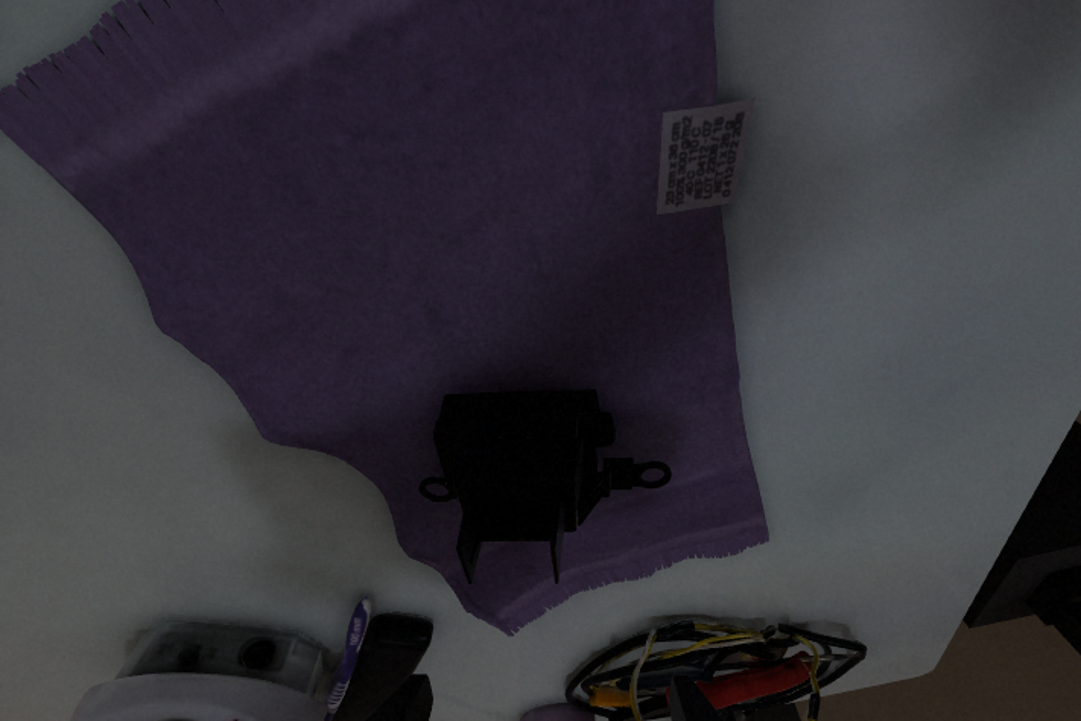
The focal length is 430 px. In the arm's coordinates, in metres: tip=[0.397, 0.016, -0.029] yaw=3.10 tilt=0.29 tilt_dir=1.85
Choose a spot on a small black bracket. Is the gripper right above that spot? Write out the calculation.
Small black bracket: pixel (507, 507)
Spot straight below the gripper: (544, 489)
Error right in the image ≈ -0.015 m
Error up in the image ≈ -0.010 m
Image right, in the arm's axes = (cos(yaw), sin(yaw)) = (cos(3.10), sin(3.10)) = (-0.999, 0.042)
Image up, in the arm's axes = (-sin(yaw), cos(yaw)) = (-0.042, -0.999)
Move = error right · image right + error up · image up = -0.015 · (-0.999, 0.042) + (-0.010) · (-0.042, -0.999) = (0.015, 0.009) m
New position = tip + move = (0.397, 0.016) + (0.015, 0.009) = (0.412, 0.025) m
Distance to move = √(0.015² + 0.009²) = 0.017 m
Lined up (within 0.02 m)? 0.017 < 0.02, so yes
